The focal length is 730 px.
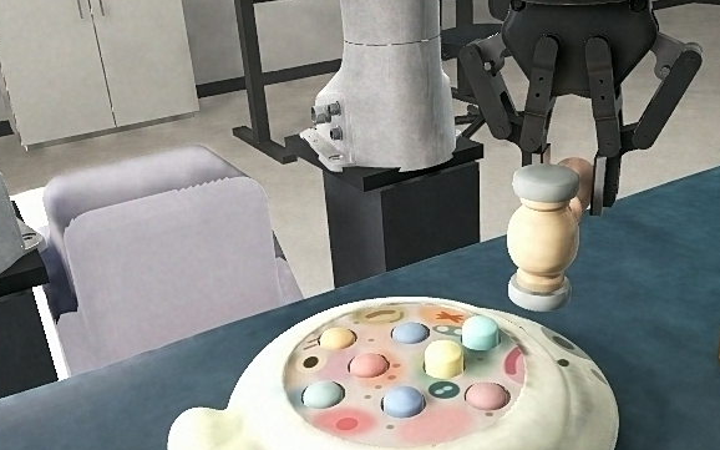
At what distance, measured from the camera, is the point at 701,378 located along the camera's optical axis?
464 mm

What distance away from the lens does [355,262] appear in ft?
3.003

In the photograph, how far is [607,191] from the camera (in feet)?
1.398

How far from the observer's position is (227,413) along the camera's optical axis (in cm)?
41.1

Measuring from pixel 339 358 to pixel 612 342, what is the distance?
0.670ft

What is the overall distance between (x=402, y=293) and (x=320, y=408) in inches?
8.49

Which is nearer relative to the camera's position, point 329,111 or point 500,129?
point 500,129

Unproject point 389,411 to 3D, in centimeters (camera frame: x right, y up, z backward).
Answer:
(1.5, -9.7, -38.1)

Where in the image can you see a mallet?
(546, 222)

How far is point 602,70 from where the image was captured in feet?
1.283

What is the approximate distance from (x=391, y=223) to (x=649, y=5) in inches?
18.96

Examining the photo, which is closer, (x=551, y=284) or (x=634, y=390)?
(x=551, y=284)

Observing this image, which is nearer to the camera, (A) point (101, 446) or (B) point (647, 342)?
(A) point (101, 446)

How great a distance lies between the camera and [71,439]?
1.512ft

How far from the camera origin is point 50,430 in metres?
0.470

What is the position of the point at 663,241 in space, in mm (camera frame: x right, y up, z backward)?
(269, -14, -643)

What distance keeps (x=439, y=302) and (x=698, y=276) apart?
0.800ft

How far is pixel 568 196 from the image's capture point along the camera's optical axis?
35.5 cm
